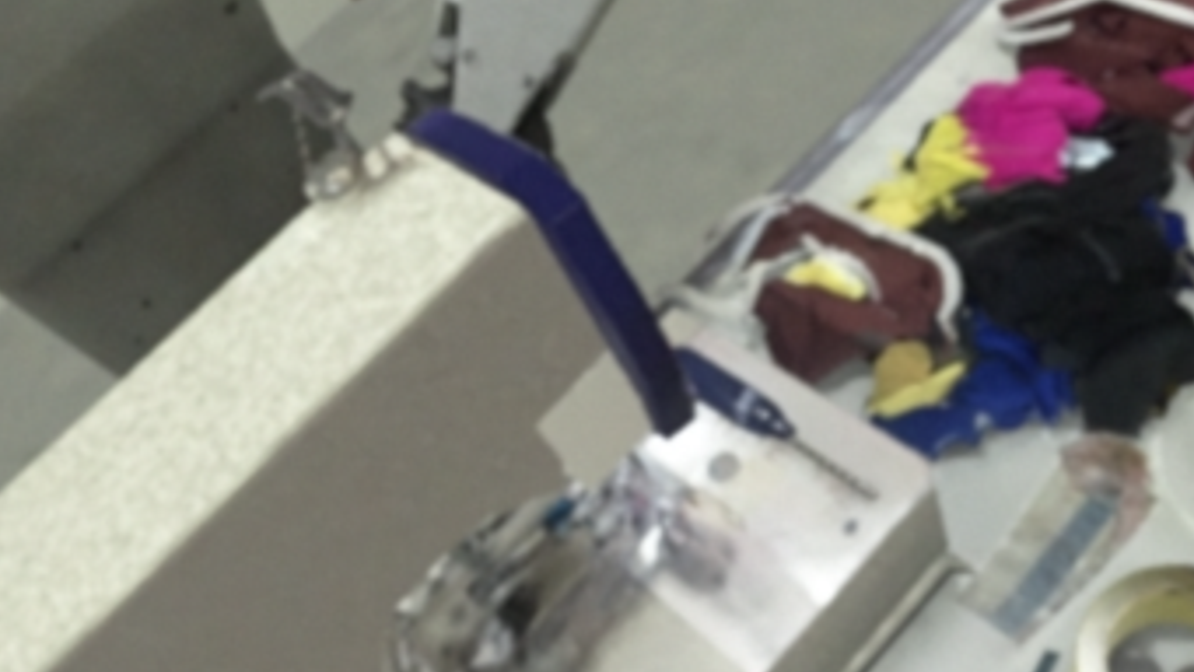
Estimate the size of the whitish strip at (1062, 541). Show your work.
True size ≈ 12.6 cm
Opposite edges: (1001, 632), (1129, 444)
Size in pixels = √((1129 − 1001)² + (632 − 444)²) = 227 px
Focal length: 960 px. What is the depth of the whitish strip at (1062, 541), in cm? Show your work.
Depth = focal length × true size ÷ size in pixels = 960 × 12.6 ÷ 227 = 53.3 cm
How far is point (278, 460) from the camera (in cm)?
28.9
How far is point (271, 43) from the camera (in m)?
0.469
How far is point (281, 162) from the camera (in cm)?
51.1
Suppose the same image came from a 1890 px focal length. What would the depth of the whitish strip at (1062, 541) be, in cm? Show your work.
Depth = focal length × true size ÷ size in pixels = 1890 × 12.6 ÷ 227 = 104.9 cm
